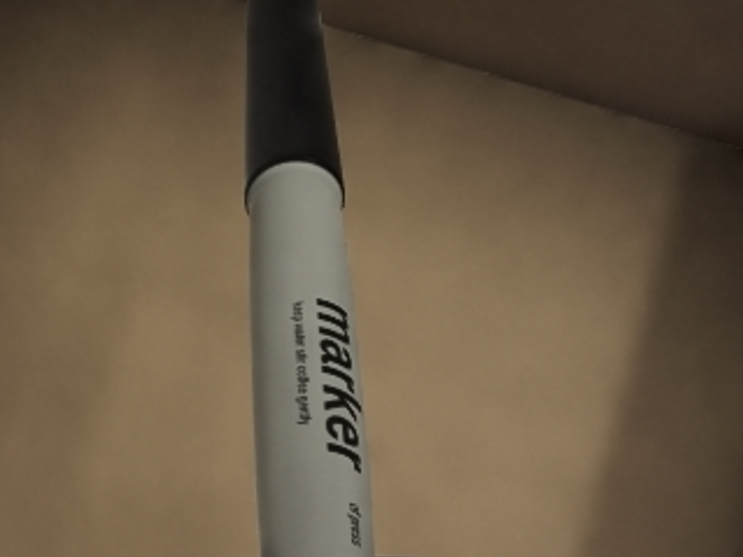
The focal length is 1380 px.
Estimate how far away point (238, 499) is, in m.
0.358
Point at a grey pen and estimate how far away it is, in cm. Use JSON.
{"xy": [313, 481], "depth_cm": 13.1}
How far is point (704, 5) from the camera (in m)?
0.315
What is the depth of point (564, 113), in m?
0.377
